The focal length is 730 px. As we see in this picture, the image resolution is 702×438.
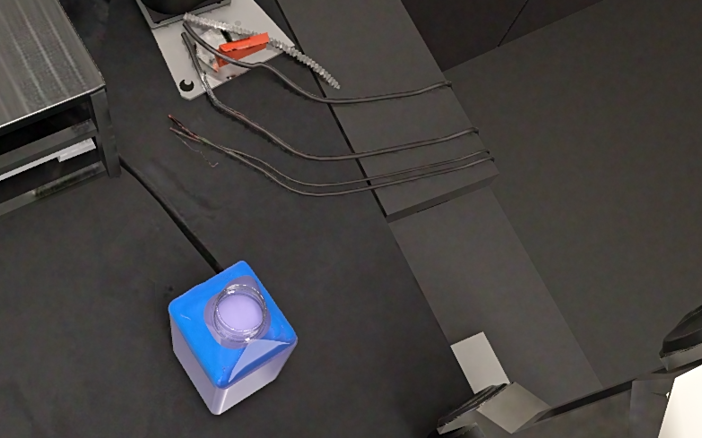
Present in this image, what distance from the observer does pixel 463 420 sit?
541mm

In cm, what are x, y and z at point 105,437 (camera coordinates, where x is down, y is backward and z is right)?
(18.5, -59.3, -20.8)

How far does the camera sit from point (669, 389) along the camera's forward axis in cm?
29.3

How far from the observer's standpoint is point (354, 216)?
721mm

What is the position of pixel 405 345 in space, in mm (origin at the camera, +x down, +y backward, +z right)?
(117, -680, 50)

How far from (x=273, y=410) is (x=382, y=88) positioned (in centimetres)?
36.3

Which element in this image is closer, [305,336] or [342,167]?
[305,336]

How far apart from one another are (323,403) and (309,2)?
1.452 feet

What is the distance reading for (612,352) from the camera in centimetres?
153.6

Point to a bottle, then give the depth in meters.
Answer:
(226, 355), 0.494 meters

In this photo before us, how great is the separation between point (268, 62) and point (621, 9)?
1.410 m

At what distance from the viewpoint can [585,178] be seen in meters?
1.688

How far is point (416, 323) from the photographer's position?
0.690 metres

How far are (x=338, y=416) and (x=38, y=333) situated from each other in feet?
0.903

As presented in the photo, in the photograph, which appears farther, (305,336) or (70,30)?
(305,336)

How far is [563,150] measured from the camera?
170.5 centimetres

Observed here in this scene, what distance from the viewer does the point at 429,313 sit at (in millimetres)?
698

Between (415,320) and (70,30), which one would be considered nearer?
(70,30)
